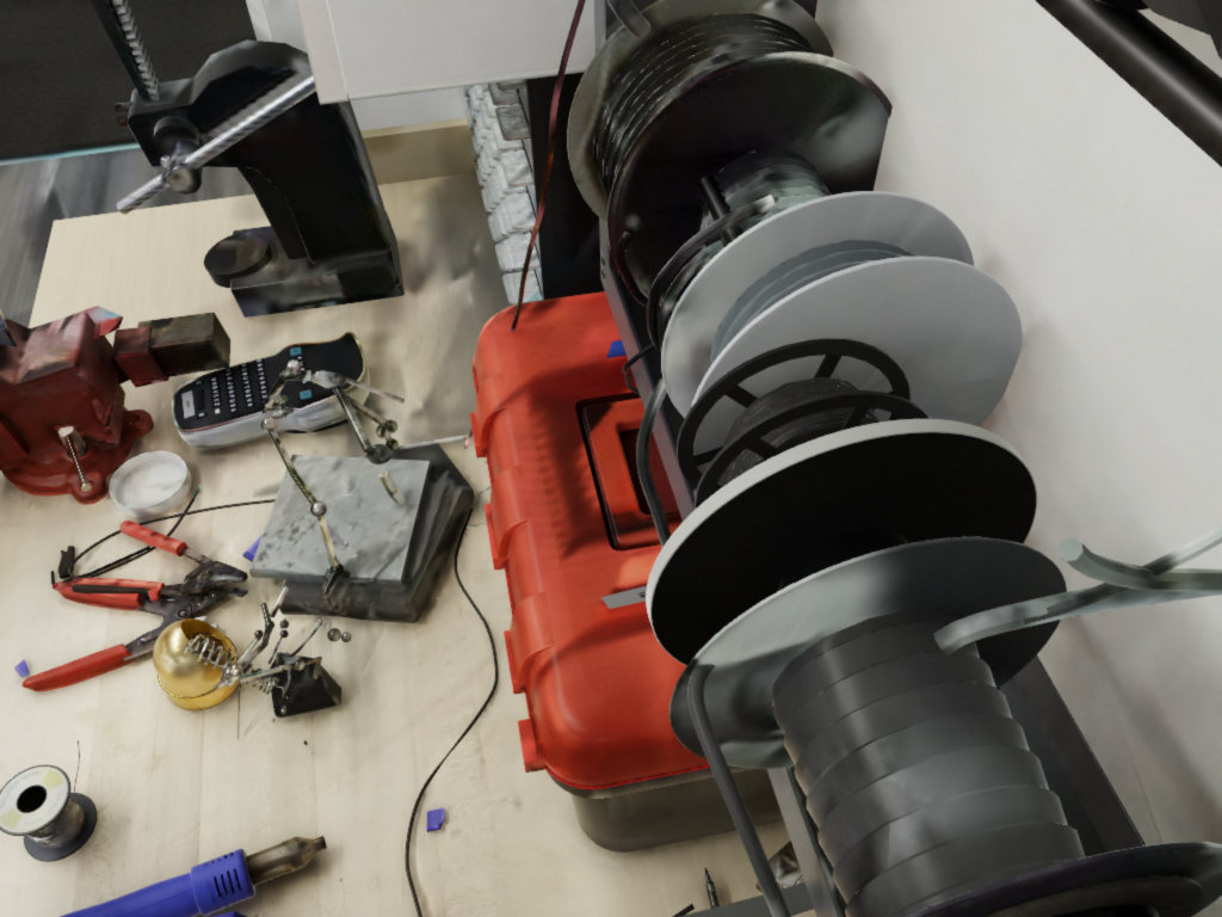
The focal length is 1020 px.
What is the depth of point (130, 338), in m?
1.06
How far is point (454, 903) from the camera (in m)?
0.78
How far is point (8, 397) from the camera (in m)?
0.99
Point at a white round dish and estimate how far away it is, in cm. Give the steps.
Location: (134, 485)
Opposite edges: (114, 502), (187, 465)
Apparent size = √((187 - 114)² + (502 - 465)²) = 82 px
Real size ≈ 7.9 cm
Distance = focal length · real size / apparent size = 1020 · 7.9 / 82 = 98.3 cm
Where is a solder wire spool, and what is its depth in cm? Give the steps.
Location: (35, 787)
Opposite edges: (30, 767), (75, 852)
Apparent size = √((75 - 30)² + (852 - 767)²) = 96 px
Real size ≈ 7.7 cm
Distance = focal length · real size / apparent size = 1020 · 7.7 / 96 = 81.8 cm
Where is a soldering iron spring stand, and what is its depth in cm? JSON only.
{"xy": [315, 684], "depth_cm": 86.6}
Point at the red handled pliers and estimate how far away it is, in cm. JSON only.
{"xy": [113, 658], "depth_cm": 90.8}
